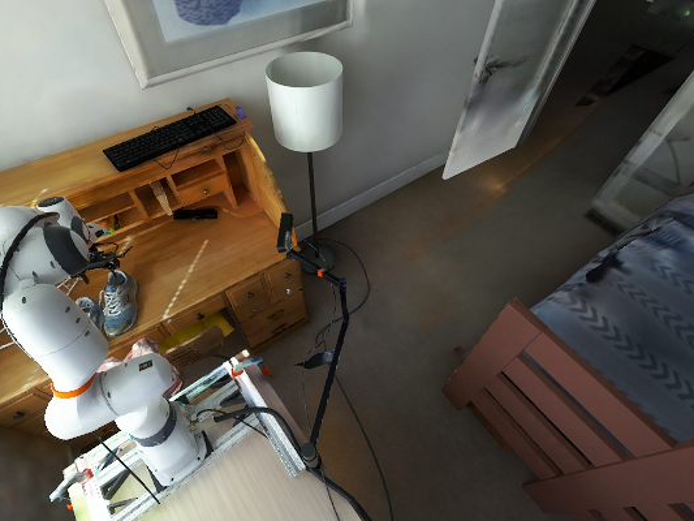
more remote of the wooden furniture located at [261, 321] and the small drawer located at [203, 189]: wooden furniture
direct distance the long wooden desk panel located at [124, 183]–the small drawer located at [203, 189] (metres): 0.30
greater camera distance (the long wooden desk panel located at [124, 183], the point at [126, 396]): long wooden desk panel located at [124, 183]
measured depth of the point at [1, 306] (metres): 0.62
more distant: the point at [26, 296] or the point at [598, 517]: point at [598, 517]
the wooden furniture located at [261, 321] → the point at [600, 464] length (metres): 1.43
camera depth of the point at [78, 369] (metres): 0.68
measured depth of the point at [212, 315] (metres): 1.62
